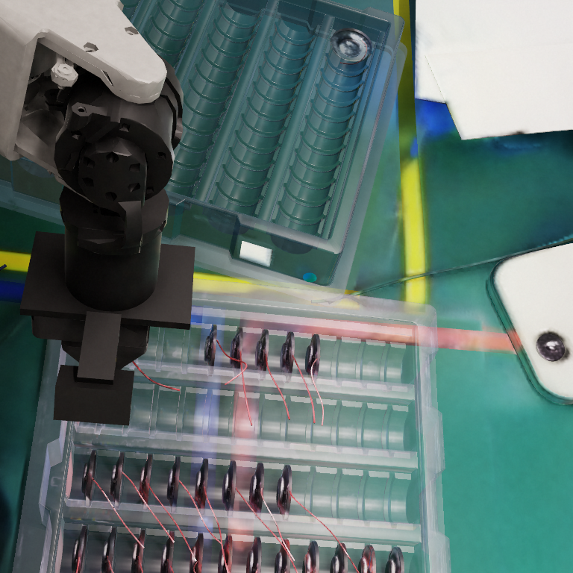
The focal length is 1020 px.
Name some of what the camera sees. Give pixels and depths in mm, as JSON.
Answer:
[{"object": "thin cord", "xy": [448, 270], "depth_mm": 882}, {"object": "black round speaker", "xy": [285, 366], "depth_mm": 784}]

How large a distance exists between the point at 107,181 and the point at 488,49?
1.795 feet

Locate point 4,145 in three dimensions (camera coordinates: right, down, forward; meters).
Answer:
(-0.154, -0.077, 0.555)

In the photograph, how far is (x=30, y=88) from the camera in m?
0.605

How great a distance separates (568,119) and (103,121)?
550 millimetres

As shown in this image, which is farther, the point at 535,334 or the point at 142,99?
the point at 535,334

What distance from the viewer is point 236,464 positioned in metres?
0.728

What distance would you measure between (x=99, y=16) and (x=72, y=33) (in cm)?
2.3

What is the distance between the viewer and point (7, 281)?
32.08 inches

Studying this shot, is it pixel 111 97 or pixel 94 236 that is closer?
pixel 111 97

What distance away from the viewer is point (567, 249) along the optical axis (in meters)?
0.903

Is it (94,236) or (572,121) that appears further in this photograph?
(572,121)

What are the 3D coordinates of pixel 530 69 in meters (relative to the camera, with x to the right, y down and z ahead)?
(0.228, -0.203, 0.952)

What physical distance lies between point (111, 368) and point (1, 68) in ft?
0.565

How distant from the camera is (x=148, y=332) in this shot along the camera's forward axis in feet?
2.100

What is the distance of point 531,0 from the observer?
39.56 inches

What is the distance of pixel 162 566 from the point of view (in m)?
0.690

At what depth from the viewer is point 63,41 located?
0.507 metres
